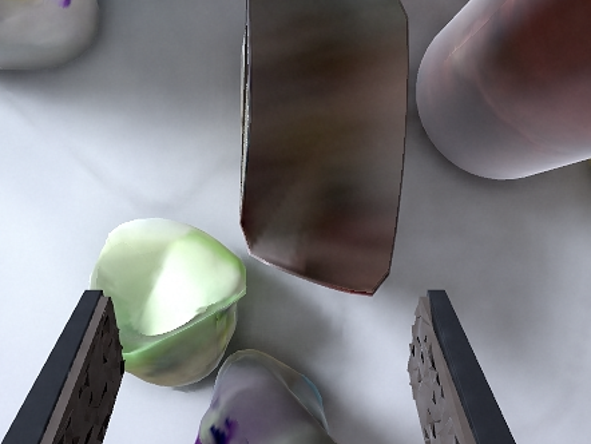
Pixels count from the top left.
> In this picture, how far from the camera is the light green container at column 181, row 344? Report lengths in cm.
24.8
> How much distance separates the camera from the dark brown box at column 301, row 209? Report lengths in cm.
16.6
> Who is nearer to the camera, the spot at column 452, row 401 or the spot at column 281, row 432?
spot at column 452, row 401
> depth from camera for the spot at column 225, row 3
Report lengths in cm.
28.2
> Distance from the light green container at column 181, row 344 to the dark brown box at column 301, row 209? Report lengths in cm.
11.0
